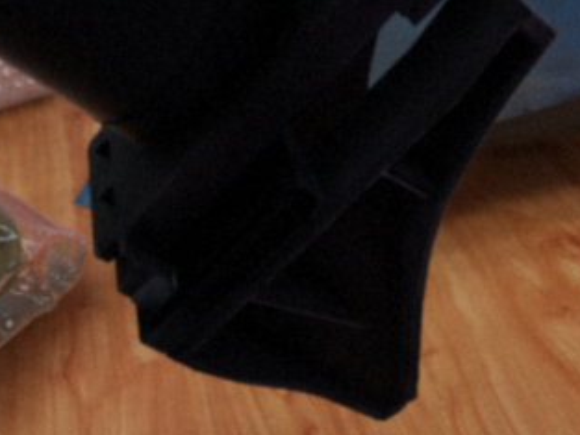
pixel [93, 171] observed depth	9.5 inches.
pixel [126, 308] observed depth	22.7 inches.
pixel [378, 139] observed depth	7.4 inches.
